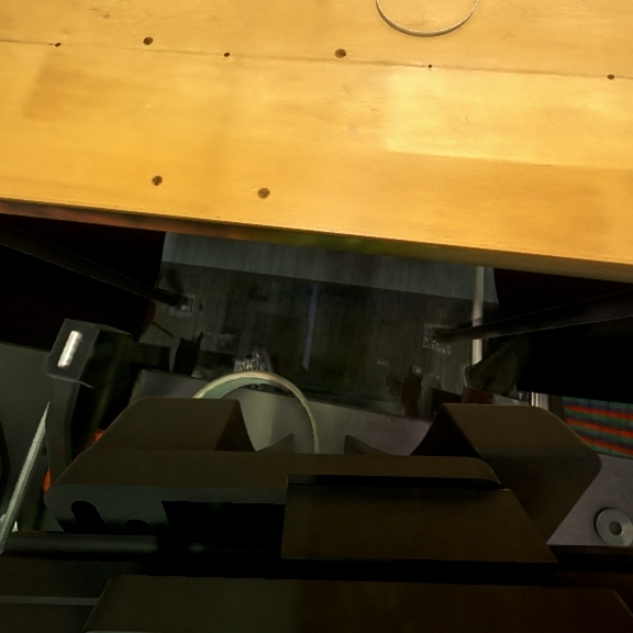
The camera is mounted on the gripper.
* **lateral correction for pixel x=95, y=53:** left
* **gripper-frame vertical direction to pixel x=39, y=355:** up
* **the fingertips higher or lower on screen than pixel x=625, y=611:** higher
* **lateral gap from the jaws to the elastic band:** right: 2.1 inches
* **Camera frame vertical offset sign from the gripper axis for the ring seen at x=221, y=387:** up
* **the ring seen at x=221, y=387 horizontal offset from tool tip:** left: 2.4 inches
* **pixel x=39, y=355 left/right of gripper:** left
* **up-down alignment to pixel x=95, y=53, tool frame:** up: 9.2 inches
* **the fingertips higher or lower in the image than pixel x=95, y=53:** lower
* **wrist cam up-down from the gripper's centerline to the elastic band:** up: 9.9 inches
